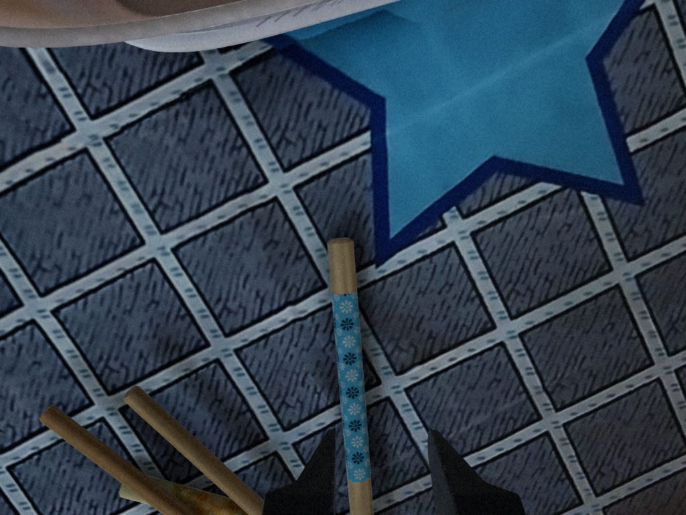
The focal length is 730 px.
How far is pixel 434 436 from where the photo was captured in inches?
6.29

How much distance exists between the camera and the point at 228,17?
0.09 metres

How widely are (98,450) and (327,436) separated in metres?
0.11

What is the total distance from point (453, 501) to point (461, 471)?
13 millimetres

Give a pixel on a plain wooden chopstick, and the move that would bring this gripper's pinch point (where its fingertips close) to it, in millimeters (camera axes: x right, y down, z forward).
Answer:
(161, 498), offset (-69, 39, 74)

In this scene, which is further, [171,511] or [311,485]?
[171,511]

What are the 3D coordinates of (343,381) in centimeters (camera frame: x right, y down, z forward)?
(0.0, 4.1, 23.8)

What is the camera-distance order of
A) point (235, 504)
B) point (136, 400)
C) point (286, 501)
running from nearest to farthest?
point (286, 501) < point (136, 400) < point (235, 504)

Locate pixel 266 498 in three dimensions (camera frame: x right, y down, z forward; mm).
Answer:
(-14, 43, 131)

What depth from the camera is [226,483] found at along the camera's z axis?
0.789 feet

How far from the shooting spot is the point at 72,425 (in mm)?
232

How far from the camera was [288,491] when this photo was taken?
0.13m

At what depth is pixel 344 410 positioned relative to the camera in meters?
0.24

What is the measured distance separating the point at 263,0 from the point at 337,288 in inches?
5.75

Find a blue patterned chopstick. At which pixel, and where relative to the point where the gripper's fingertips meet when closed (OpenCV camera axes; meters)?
(344, 308), offset (-0.008, -0.025, 0.065)

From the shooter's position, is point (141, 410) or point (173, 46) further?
point (141, 410)

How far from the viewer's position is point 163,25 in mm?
91

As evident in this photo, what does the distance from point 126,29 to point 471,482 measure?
0.325 ft

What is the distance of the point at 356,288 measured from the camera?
23.5 centimetres
